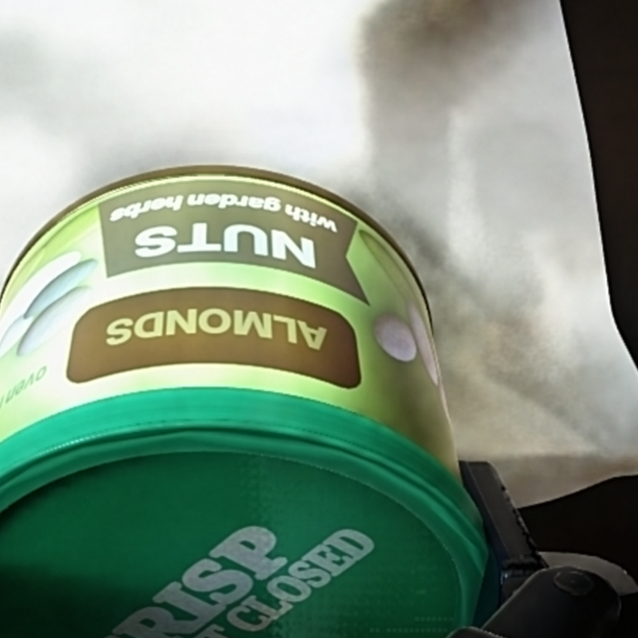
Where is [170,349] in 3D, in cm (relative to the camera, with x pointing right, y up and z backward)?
(-2.1, -0.4, -15.3)

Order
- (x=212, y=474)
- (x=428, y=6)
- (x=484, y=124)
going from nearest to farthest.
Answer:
(x=212, y=474) < (x=428, y=6) < (x=484, y=124)

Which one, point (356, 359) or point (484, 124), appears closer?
point (356, 359)

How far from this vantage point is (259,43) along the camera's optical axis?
0.187 metres

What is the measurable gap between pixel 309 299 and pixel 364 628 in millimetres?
52

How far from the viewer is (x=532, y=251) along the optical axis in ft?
0.714

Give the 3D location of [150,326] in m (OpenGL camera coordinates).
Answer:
(-0.024, -0.001, -0.158)

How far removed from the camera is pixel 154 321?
15.9 centimetres

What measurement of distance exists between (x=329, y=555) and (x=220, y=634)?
2.5 cm

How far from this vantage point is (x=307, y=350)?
0.518ft

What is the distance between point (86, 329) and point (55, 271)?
0.022 metres

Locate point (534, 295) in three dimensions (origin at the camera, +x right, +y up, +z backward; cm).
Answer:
(4.2, 0.4, -22.2)

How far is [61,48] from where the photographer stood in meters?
0.189

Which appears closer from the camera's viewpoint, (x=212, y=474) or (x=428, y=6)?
(x=212, y=474)

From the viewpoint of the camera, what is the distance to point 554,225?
21.6cm

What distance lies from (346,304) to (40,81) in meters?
0.068

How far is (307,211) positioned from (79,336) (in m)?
0.046

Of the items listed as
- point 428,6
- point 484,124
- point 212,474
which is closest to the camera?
point 212,474

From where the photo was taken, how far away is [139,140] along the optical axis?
20.1cm

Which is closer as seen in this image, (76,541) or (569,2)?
(76,541)

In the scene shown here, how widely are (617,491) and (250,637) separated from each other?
0.128 m

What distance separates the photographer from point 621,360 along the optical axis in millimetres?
233

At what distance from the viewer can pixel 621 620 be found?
0.145 meters
